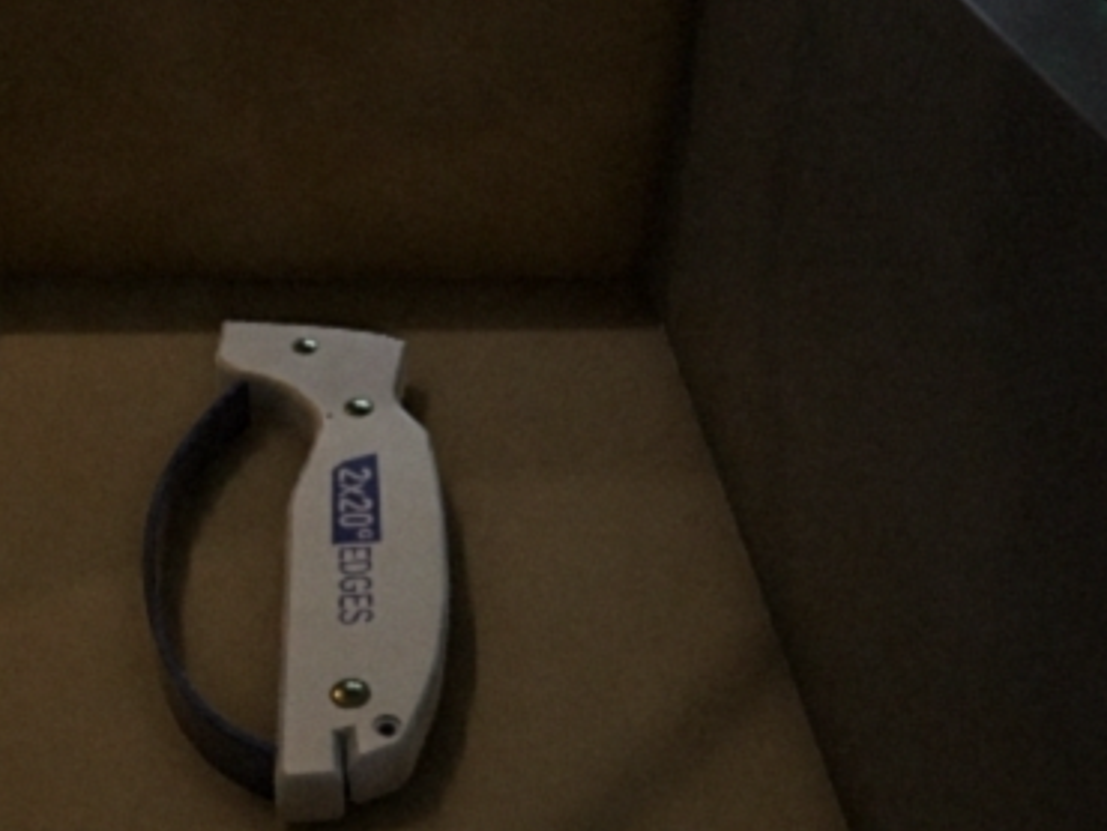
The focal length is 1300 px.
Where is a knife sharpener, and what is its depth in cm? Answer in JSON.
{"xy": [351, 509], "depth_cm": 28.2}
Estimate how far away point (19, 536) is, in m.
0.292
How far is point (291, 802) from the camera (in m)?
0.230
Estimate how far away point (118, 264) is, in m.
0.374
